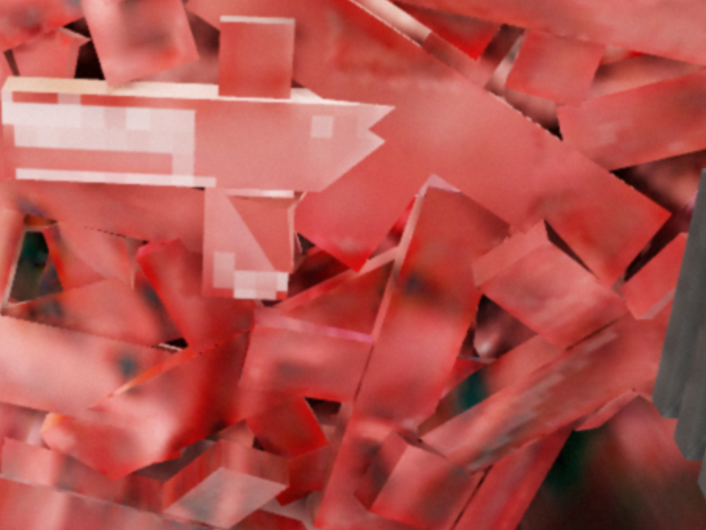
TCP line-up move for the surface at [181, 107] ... Left: 0.6 cm, up: 0.1 cm.
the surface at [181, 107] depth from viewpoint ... 9.3 cm.
